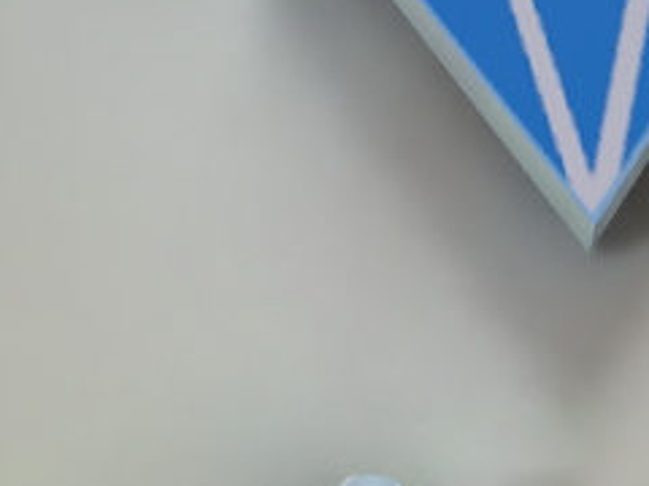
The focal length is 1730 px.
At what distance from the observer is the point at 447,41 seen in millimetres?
117

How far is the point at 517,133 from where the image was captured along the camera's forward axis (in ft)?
0.372

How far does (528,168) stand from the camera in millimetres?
115

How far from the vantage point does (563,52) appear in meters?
0.115

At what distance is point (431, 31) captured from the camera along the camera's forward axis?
118mm

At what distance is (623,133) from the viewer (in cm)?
11.2

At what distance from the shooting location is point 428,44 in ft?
0.395
